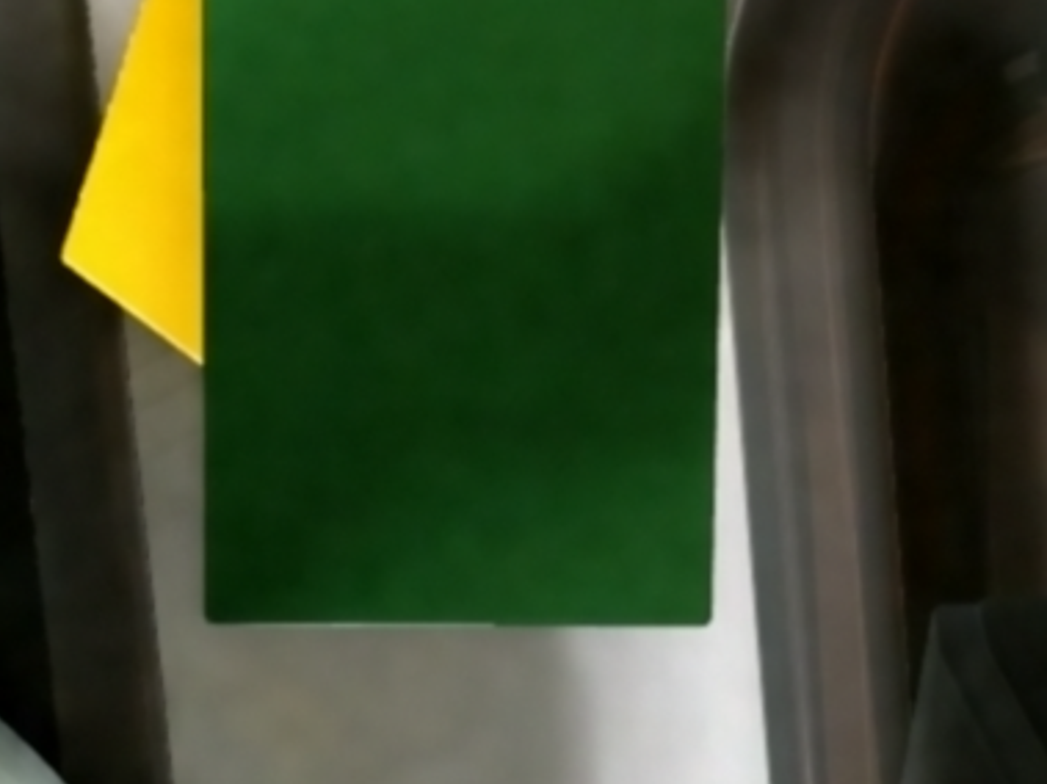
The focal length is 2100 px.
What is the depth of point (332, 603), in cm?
10.5
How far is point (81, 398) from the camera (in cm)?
17.7
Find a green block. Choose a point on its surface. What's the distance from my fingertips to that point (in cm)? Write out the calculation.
Where the fingertips would meet: pixel (414, 783), depth ≈ 9.3 cm
Green block: pixel (368, 106), depth ≈ 10.2 cm
Forward = object depth - fingertip depth = 10.2 - 9.3 = 0.9 cm
Right of the fingertips ≈ -0.2 cm
Down from the fingertips ≈ -3.2 cm
Total distance = √(forward² + right² + down²) = √(0.9² + (-0.2)² + (-3.2)²) = 3.3 cm
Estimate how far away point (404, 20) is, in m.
0.102
